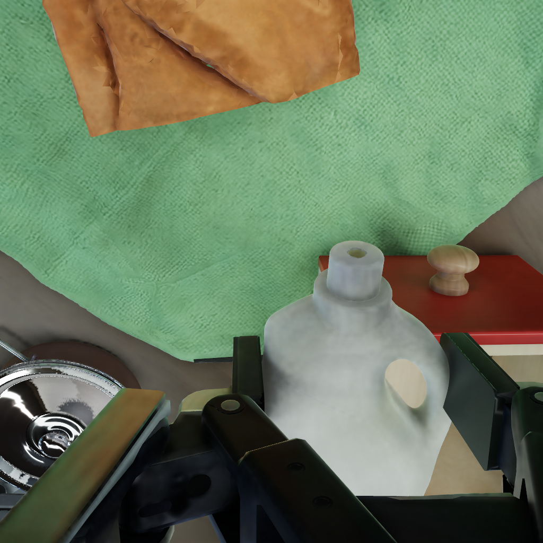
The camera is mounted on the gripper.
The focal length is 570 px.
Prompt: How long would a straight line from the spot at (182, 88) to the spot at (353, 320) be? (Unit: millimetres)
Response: 111

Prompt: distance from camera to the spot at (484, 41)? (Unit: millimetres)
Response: 268

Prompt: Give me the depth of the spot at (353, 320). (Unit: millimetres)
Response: 138

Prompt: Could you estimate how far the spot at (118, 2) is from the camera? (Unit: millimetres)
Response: 190

